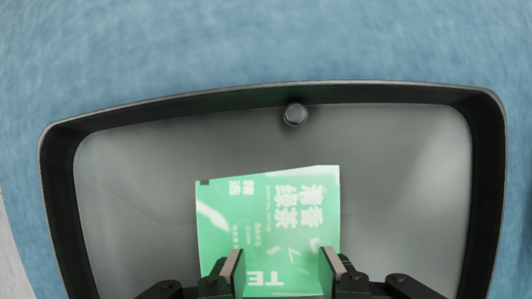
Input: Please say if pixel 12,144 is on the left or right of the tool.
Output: left
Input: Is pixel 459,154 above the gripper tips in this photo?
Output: yes
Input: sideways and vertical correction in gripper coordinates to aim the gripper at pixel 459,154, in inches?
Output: right by 4.8, then up by 2.5
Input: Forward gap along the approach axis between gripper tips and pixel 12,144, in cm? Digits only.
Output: 2.9
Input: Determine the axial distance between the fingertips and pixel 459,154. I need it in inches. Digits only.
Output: 0.8
